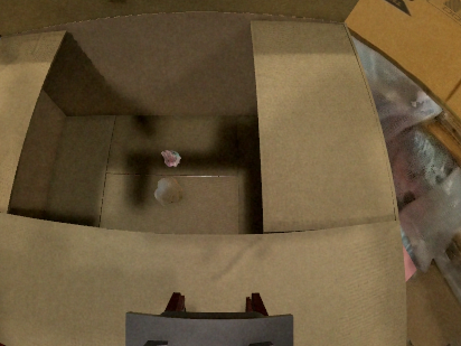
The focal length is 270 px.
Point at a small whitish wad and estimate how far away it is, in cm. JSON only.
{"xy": [168, 195], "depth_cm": 42.4}
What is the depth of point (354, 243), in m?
0.189
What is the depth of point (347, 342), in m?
0.149
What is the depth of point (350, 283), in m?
0.173
